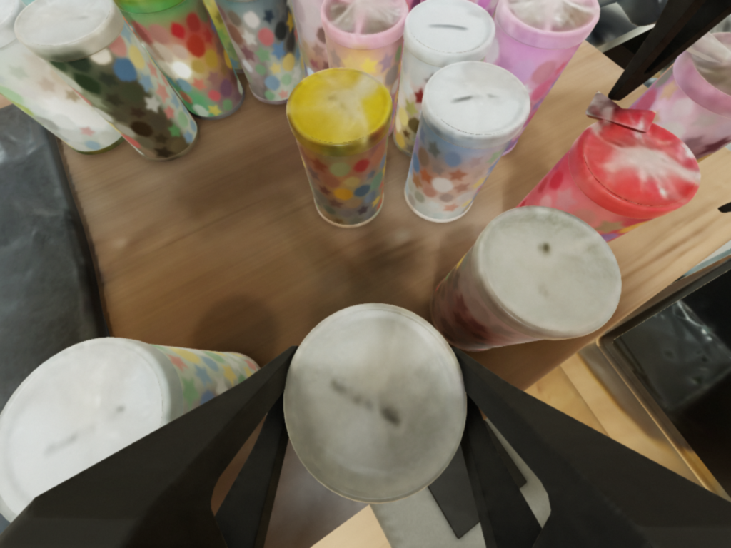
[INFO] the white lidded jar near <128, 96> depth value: 205 mm.
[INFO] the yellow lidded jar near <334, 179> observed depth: 178 mm.
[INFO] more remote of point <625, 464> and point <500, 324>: Point <500, 324>.
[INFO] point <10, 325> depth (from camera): 197 mm.
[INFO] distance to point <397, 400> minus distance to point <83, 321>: -107 mm.
